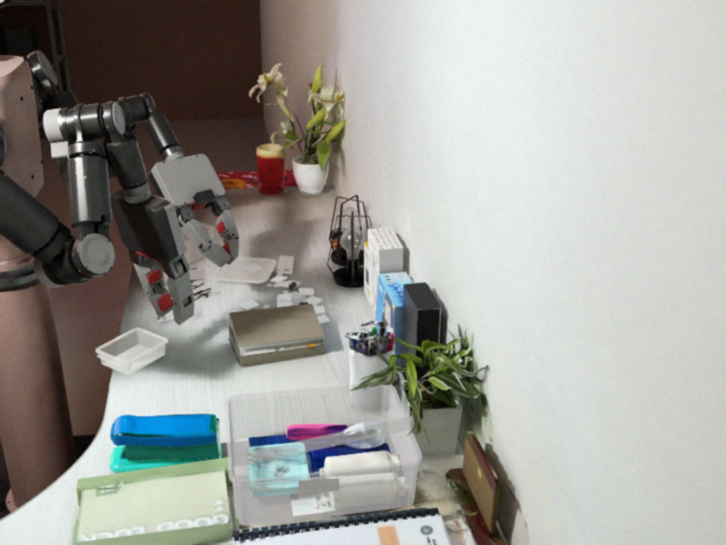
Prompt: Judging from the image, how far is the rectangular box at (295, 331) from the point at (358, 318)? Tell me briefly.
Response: 21 cm

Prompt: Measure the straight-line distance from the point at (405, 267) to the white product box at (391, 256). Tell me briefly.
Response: It's about 7 cm.

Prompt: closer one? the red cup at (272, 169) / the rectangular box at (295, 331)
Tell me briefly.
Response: That would be the rectangular box.

